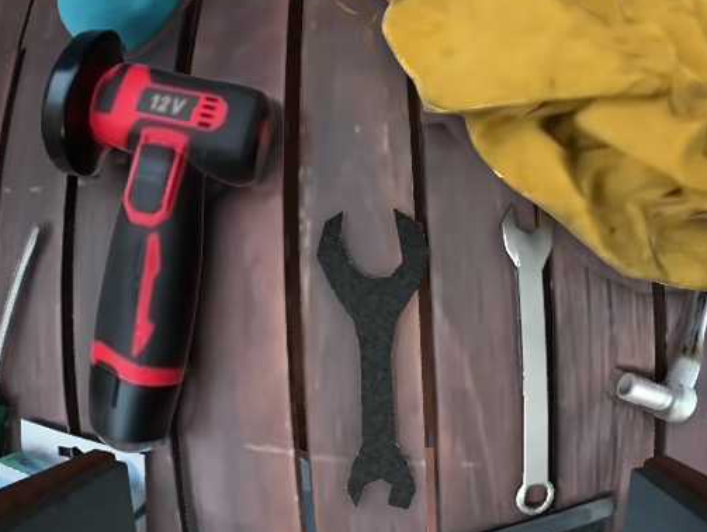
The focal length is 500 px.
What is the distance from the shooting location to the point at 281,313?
0.868 feet

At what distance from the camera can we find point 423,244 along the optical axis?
0.261 m

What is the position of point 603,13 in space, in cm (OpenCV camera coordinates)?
(12.7, -12.9, 20.7)

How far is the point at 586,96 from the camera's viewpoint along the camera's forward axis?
208 mm

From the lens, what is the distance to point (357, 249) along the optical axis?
265 mm

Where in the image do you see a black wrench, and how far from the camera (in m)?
[371,320], 0.259 m

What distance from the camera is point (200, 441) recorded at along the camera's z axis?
0.261m

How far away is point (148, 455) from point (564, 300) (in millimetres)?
256

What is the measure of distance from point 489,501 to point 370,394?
0.093m

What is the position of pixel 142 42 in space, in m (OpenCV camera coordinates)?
(-0.140, -0.141, 0.280)

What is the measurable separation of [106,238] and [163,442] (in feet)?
0.402

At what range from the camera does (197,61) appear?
0.279m

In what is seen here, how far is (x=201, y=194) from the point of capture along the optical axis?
0.830ft

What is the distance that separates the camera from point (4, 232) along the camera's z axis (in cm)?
27.8

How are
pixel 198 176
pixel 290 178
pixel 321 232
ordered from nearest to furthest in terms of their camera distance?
pixel 198 176
pixel 321 232
pixel 290 178

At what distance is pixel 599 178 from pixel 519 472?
0.555 ft

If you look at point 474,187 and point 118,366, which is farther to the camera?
point 474,187

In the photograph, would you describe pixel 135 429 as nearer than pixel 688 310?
Yes

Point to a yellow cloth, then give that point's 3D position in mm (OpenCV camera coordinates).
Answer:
(679, 187), at (160, -37, 204)
